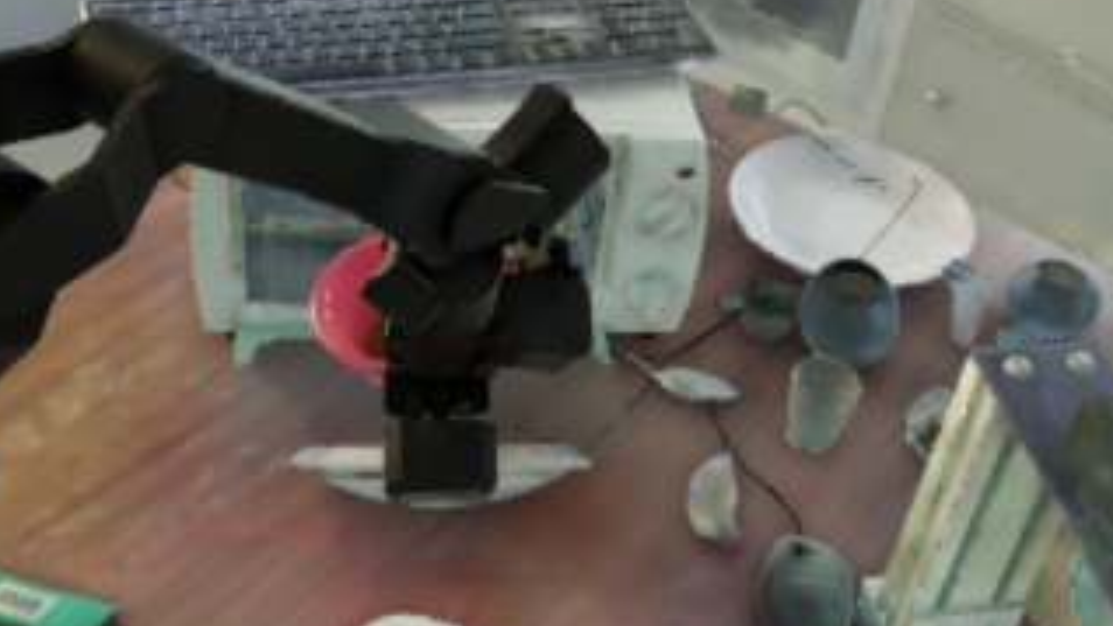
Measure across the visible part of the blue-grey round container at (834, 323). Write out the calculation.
True size: about 7.8 cm
Opposite edges: (805, 288), (895, 333)
Size in the image = sqrt((895 - 805)^2 + (333 - 288)^2) = 101 px
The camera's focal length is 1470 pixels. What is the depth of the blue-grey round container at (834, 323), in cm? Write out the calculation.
Distance = focal length * true size / size in the image = 1470 * 7.8 / 101 = 113.5 cm
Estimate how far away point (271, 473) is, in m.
1.031
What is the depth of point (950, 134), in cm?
258.9
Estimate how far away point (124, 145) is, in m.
0.476
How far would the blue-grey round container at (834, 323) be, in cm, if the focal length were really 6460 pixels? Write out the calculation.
Distance = focal length * true size / size in the image = 6460 * 7.8 / 101 = 498.9 cm
